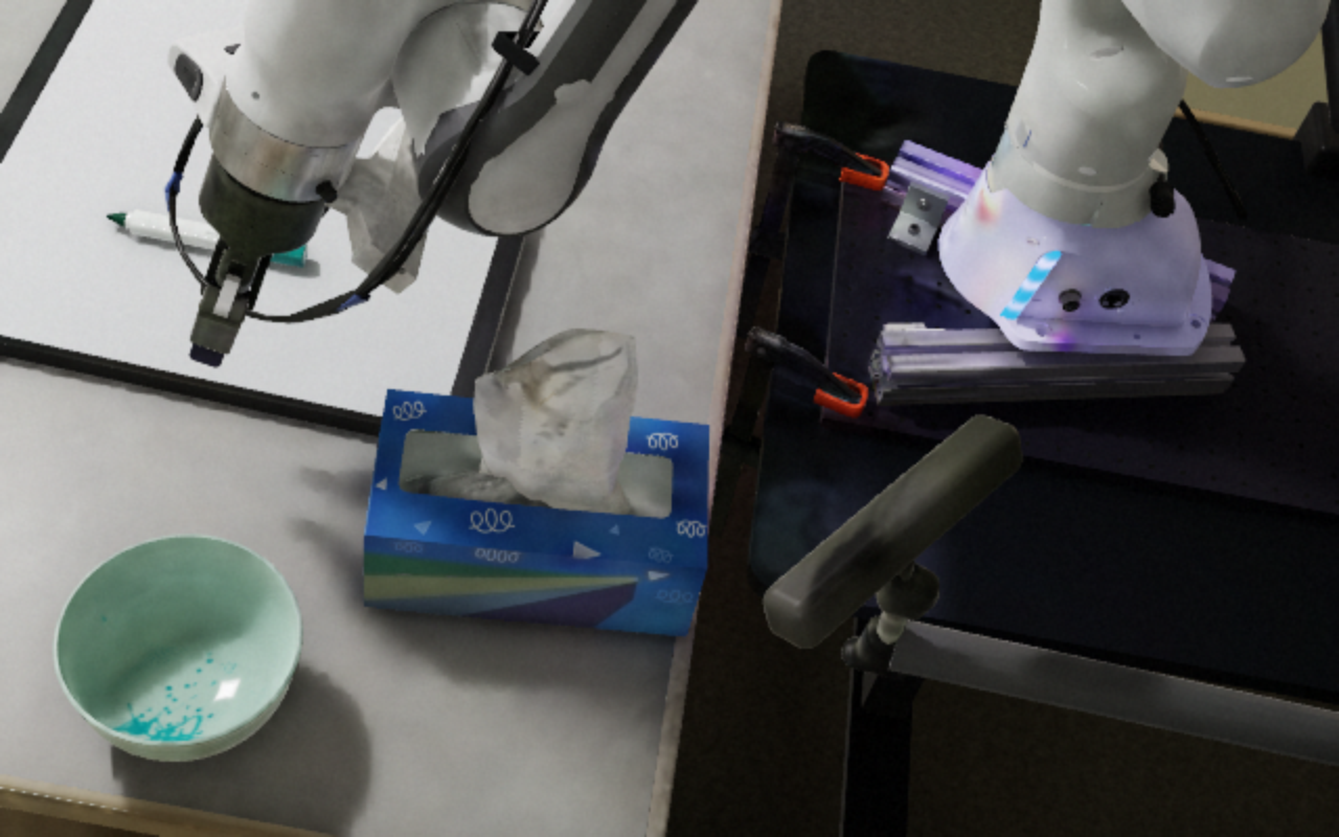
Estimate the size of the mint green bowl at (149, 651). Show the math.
Real size ≈ 15.2 cm
Edges: (94, 729), (265, 558)
Apparent size = √((265 - 94)² + (729 - 558)²) = 242 px
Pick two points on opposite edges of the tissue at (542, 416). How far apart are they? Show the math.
Real size ≈ 10.3 cm
Edges: (474, 411), (629, 423)
Apparent size = √((629 - 474)² + (423 - 411)²) = 155 px
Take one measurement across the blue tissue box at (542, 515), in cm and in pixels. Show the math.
Real size ≈ 22.4 cm
Edges: (370, 496), (706, 534)
Apparent size = √((706 - 370)² + (534 - 496)²) = 338 px
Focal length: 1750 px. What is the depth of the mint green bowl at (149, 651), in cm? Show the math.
Distance from the camera = focal length · real size / apparent size = 1750 · 15.2 / 242 = 109.9 cm
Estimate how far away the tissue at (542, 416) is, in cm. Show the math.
Distance from the camera = focal length · real size / apparent size = 1750 · 10.3 / 155 = 116.3 cm
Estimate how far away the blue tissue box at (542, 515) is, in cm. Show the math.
Distance from the camera = focal length · real size / apparent size = 1750 · 22.4 / 338 = 116.0 cm
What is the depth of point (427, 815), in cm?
112.1
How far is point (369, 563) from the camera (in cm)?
116.0
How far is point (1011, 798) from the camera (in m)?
2.034
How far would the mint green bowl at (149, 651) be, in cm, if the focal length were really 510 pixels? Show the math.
Distance from the camera = focal length · real size / apparent size = 510 · 15.2 / 242 = 32.0 cm
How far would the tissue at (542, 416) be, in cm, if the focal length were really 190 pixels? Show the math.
Distance from the camera = focal length · real size / apparent size = 190 · 10.3 / 155 = 12.6 cm
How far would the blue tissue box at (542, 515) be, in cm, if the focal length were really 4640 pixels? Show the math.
Distance from the camera = focal length · real size / apparent size = 4640 · 22.4 / 338 = 307.5 cm
